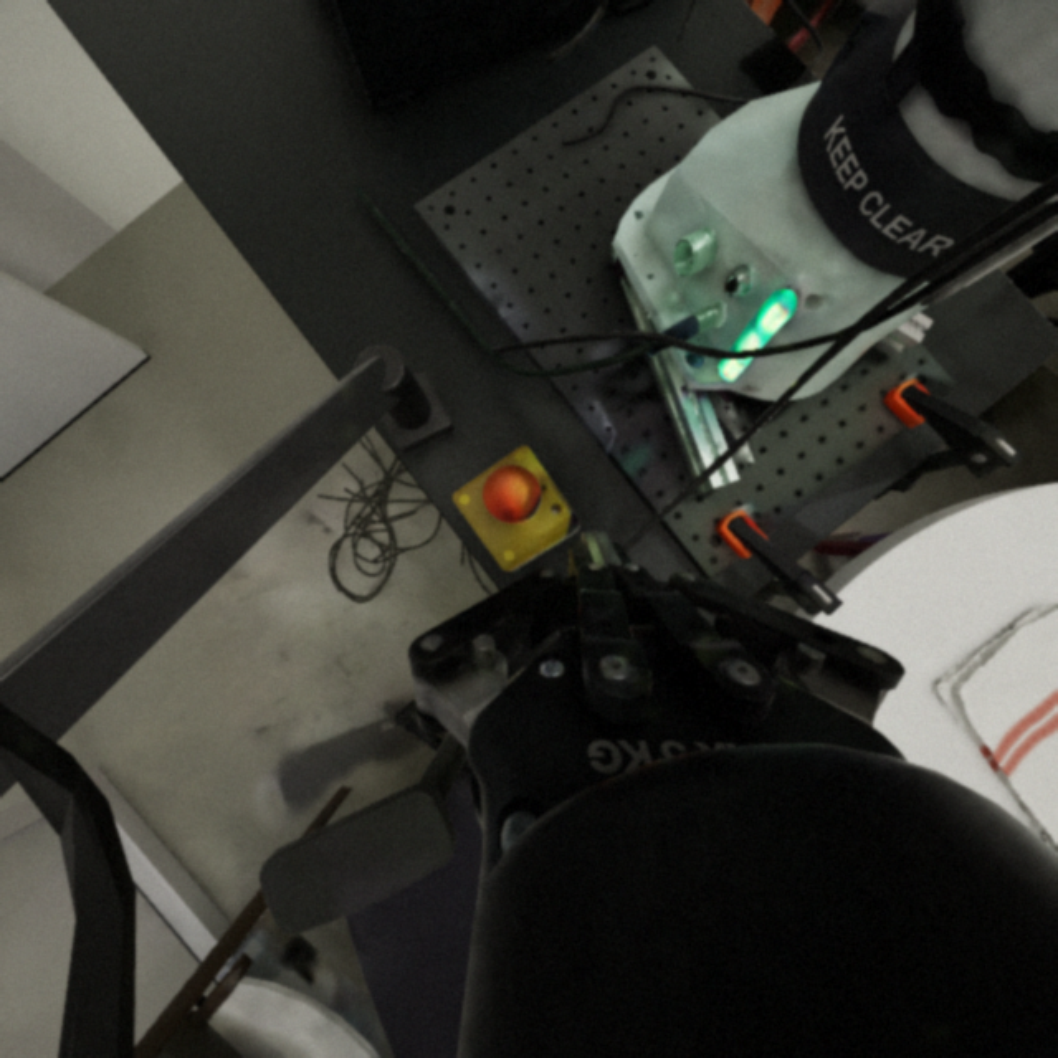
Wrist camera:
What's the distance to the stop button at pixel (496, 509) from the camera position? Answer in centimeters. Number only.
22
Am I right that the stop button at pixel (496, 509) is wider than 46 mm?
Yes
